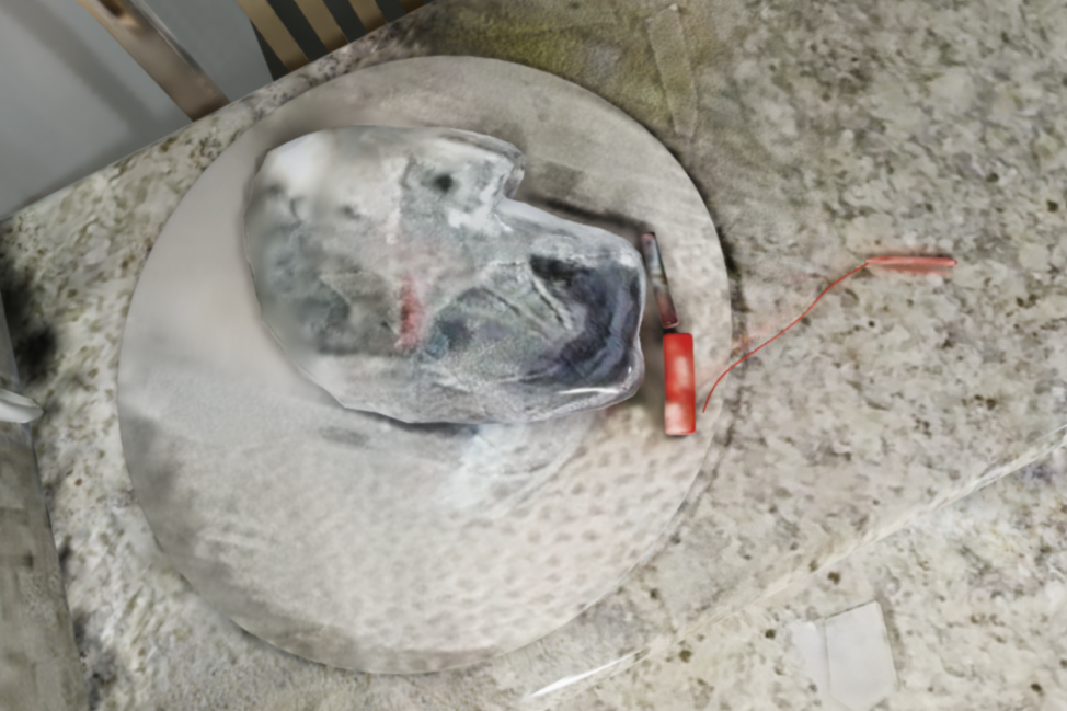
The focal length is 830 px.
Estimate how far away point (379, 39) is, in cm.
64.8
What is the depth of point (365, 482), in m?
0.54
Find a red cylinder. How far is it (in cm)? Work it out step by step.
Position in the image: (677, 359)
Endpoints: (678, 333), (681, 434)
Apparent span = √((681 − 678)² + (434 − 333)²) = 101 px
Real span ≈ 6.3 cm
Distance from the camera = focal length × real span ÷ apparent span = 830 × 6.3 ÷ 101 = 51.8 cm
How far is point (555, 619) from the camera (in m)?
0.49
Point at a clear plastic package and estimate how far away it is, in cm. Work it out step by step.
Position in the image: (520, 300)
Endpoints: (250, 270), (646, 278)
Apparent span = √((646 − 250)² + (278 − 270)²) = 396 px
Real span ≈ 26.9 cm
Distance from the camera = focal length × real span ÷ apparent span = 830 × 26.9 ÷ 396 = 56.4 cm
